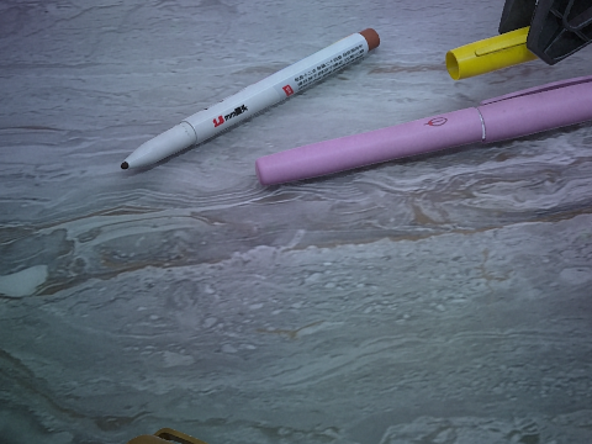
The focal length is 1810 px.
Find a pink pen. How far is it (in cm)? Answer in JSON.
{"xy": [466, 125], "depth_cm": 62.5}
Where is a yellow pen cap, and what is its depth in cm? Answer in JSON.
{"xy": [477, 56], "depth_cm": 62.5}
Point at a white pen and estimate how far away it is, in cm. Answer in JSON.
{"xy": [221, 120], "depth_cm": 65.1}
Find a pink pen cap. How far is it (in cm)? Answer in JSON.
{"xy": [530, 106], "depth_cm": 63.0}
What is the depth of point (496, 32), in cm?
72.1
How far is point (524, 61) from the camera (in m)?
0.637
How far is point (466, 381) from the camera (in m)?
0.508
